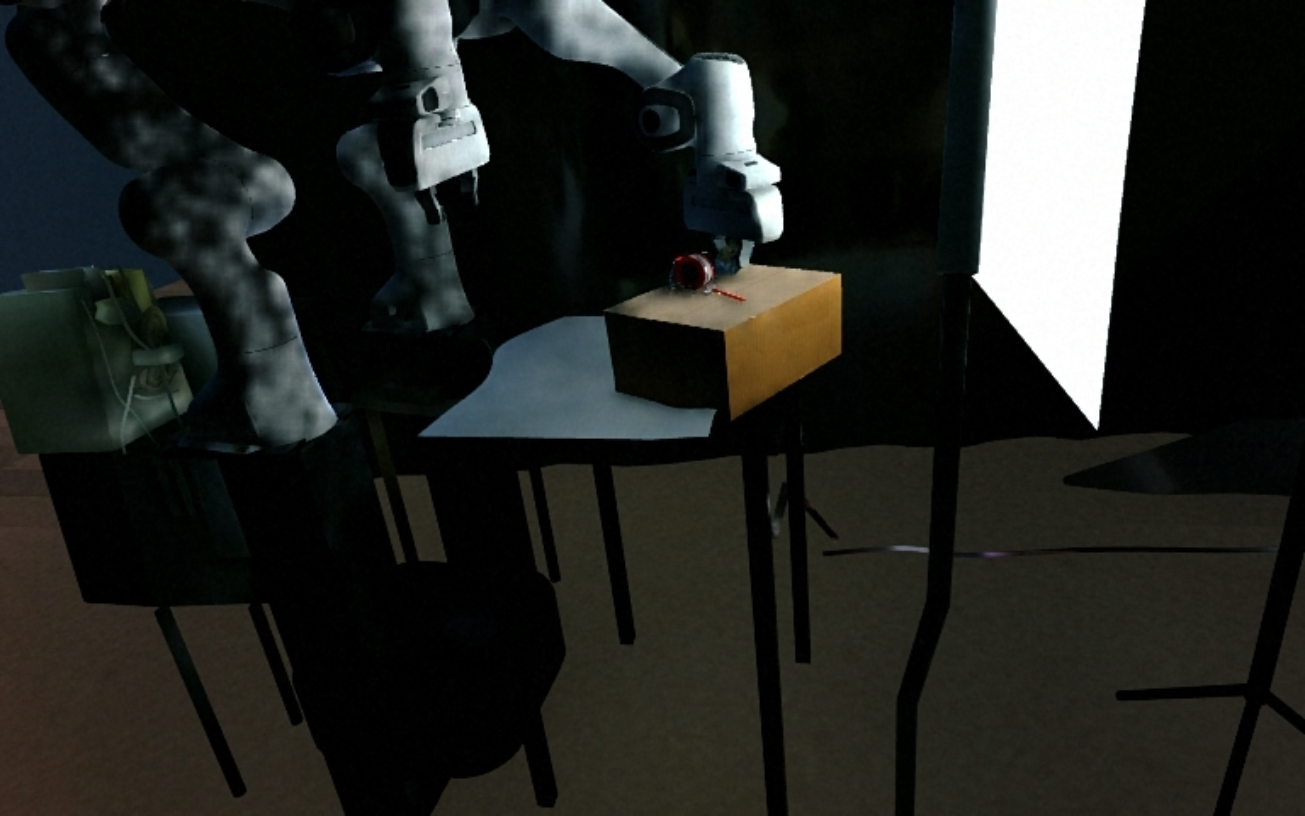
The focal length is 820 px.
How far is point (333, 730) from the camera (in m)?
1.356
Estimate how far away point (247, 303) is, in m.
1.075
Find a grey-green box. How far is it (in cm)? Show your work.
Position in the image: (56, 407)
Endpoints: (66, 269), (66, 452)
Apparent size = 452 - 269 = 183 px
True size ≈ 28.8 cm
Distance from the camera = focal length · true size / apparent size = 820 · 28.8 / 183 = 129.0 cm
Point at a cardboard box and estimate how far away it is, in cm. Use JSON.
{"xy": [689, 344], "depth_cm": 106.5}
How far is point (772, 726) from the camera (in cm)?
123.8
